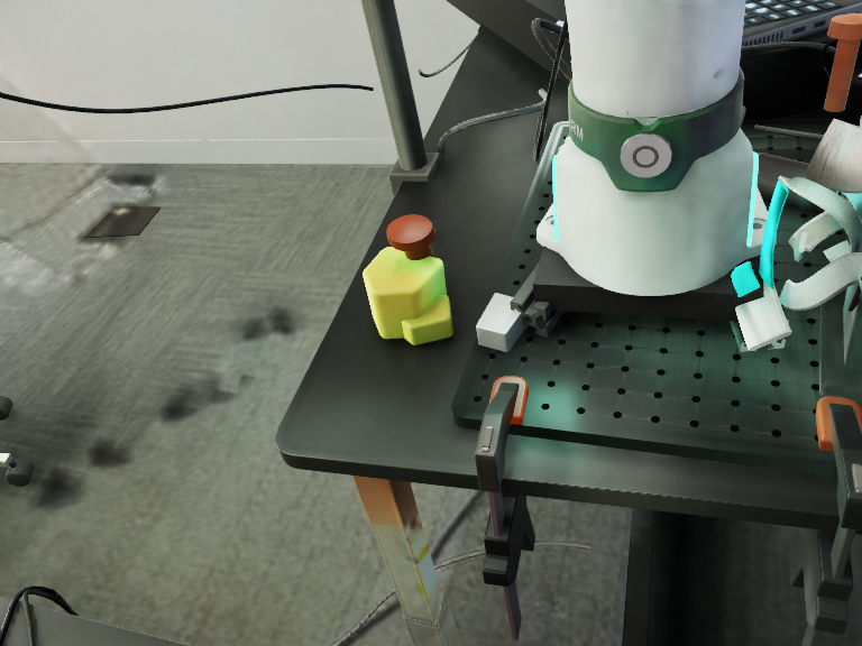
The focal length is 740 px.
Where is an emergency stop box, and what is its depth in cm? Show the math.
Position in the image: (409, 265)
Edges: (391, 221), (420, 344)
Size in pixels = sqrt((420 - 391)^2 + (344 - 221)^2) = 126 px
True size: about 10.9 cm
Distance from the camera = focal length * true size / size in pixels = 740 * 10.9 / 126 = 64.0 cm
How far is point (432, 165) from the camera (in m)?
0.860
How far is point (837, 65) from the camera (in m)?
0.502
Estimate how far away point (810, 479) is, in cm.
49.5
